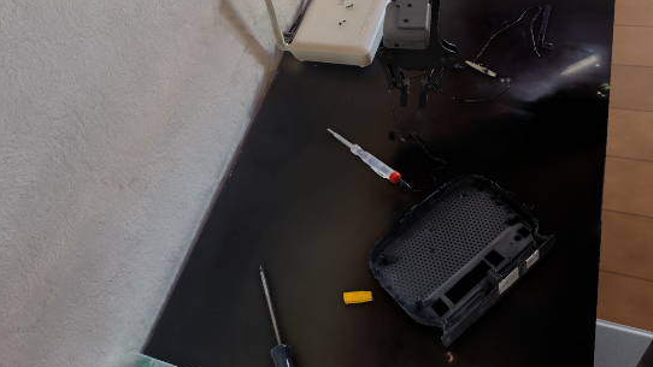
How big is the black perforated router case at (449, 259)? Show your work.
Actual size ≈ 17.8 cm
Endpoints: (401, 305), (515, 196)
Size in the image = √((515 - 401)² + (305 - 196)²) = 158 px
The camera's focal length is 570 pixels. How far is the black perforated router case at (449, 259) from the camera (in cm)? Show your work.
Distance = focal length · actual size / size in the image = 570 · 17.8 / 158 = 64.2 cm
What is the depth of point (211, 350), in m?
0.648
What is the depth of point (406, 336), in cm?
59.6
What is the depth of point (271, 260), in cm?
69.7
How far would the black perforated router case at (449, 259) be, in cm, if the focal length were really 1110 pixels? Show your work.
Distance = focal length · actual size / size in the image = 1110 · 17.8 / 158 = 125.1 cm
